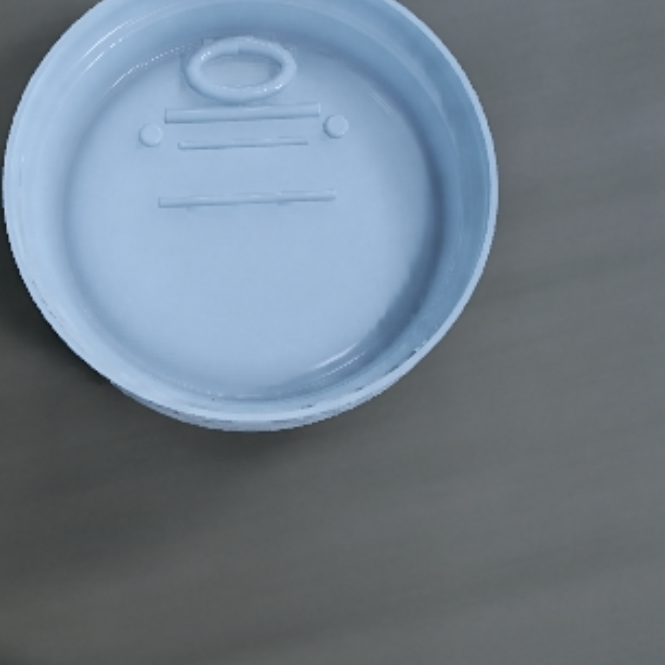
Measured in 3D, the distance from the white lid at column 274, row 243 to the spot at column 488, row 588 is 8 cm.
The range from the camera to the white lid at column 274, row 243 is 21 cm.
Between the spot at column 659, row 336 and the spot at column 477, row 206, the one lying at greater depth is the spot at column 659, row 336.
